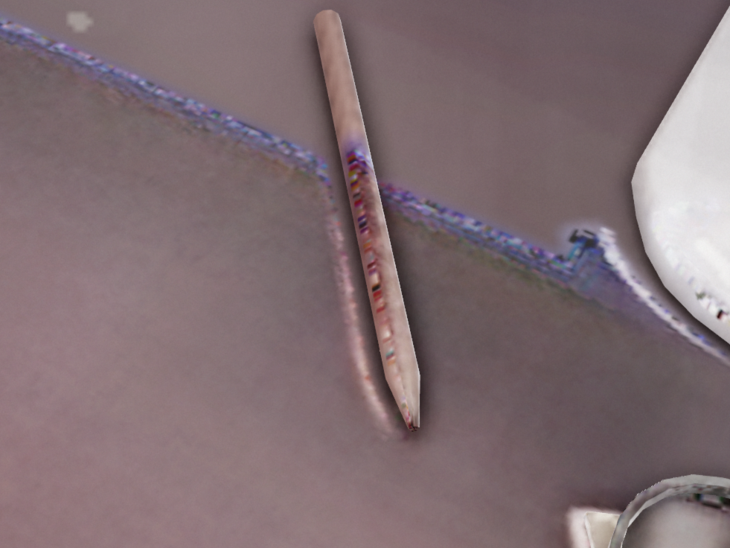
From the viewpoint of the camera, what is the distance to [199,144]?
344 mm

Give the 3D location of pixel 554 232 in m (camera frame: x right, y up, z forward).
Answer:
(0.048, 0.011, 0.332)

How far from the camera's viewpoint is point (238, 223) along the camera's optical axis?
1.073 ft

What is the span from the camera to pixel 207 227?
12.81 inches

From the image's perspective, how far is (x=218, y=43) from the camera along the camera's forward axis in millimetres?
370

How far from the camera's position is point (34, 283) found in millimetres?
310

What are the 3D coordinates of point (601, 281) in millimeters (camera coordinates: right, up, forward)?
(59, -2, 323)

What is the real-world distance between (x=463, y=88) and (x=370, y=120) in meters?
0.030

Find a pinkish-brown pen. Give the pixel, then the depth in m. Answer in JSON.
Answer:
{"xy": [372, 254], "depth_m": 0.313}

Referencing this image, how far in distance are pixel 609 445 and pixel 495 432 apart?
0.083ft

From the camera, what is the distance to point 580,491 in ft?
0.932

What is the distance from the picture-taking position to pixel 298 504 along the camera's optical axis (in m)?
0.277

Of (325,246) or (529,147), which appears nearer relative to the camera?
(325,246)

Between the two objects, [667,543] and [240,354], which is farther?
[240,354]

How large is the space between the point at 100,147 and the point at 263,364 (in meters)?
0.082

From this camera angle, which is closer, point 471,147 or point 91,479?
point 91,479

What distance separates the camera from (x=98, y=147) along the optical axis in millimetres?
341

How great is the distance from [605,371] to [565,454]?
0.026 meters
